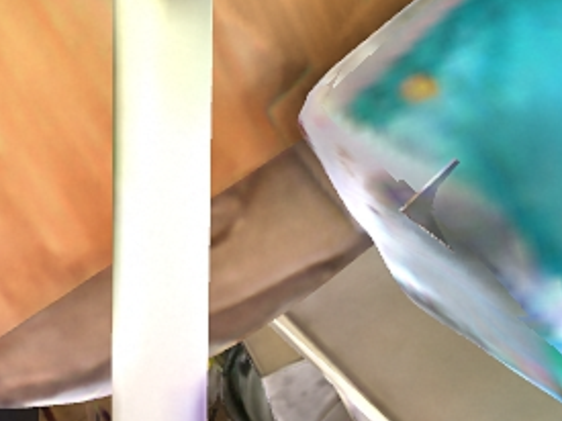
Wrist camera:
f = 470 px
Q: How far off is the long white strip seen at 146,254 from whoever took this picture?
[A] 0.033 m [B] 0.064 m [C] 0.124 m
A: B
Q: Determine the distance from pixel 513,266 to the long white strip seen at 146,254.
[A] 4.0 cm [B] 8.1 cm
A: B
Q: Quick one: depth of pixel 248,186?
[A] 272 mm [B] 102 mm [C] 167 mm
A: C
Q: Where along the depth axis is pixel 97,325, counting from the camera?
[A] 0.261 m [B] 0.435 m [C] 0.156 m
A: C
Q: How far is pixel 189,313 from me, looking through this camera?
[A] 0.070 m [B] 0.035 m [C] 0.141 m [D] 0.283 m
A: A
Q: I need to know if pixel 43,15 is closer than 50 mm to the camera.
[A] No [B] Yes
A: A
